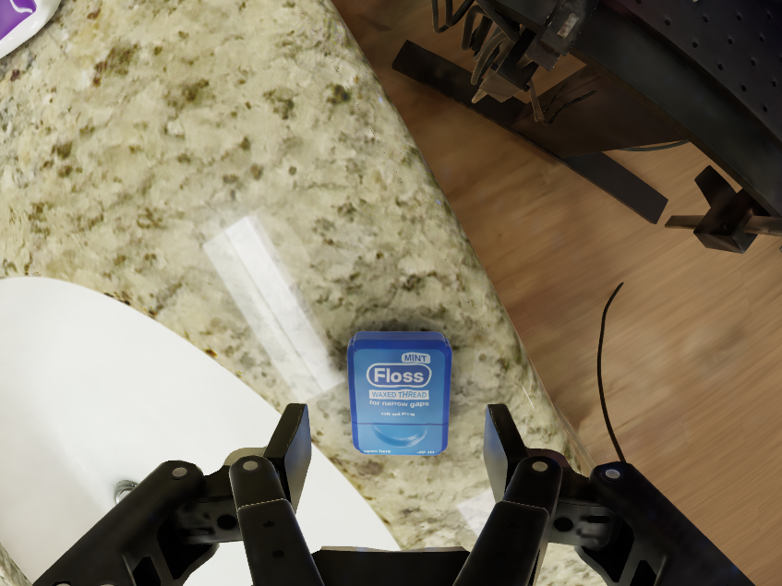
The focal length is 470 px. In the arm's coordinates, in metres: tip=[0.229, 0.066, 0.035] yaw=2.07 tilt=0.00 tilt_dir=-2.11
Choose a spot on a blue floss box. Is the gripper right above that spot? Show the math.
Blue floss box: pixel (389, 379)
Going straight down, the gripper lands at: (397, 402)
Error right in the image: about -0.003 m
Error up in the image: about 0.009 m
Image right, in the arm's axes = (cos(yaw), sin(yaw)) = (cos(2.07), sin(2.07)) = (-0.479, 0.878)
Image up, in the arm's axes = (-sin(yaw), cos(yaw)) = (-0.878, -0.479)
Move = error right * image right + error up * image up = -0.003 * (-0.479, 0.878) + 0.009 * (-0.878, -0.479) = (-0.006, -0.007) m
New position = tip + move = (0.229, 0.066) + (-0.006, -0.007) = (0.223, 0.059) m
Distance to move = sqrt((-0.006)^2 + (-0.007)^2) = 0.009 m
Lined up (within 0.02 m)? 0.009 < 0.02, so yes
